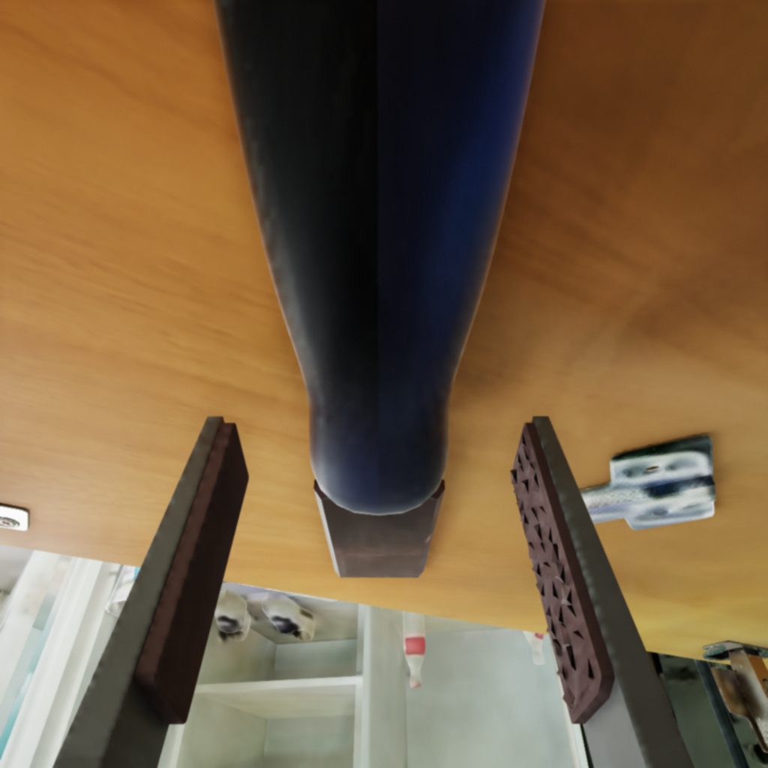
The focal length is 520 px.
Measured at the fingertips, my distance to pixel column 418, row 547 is 3.2 inches.
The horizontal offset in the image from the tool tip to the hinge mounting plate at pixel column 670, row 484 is 3.7 inches right.
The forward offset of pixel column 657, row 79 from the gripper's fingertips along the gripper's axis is 0.2 inches.
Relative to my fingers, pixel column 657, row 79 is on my right.
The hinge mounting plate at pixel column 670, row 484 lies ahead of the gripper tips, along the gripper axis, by 0.9 inches.
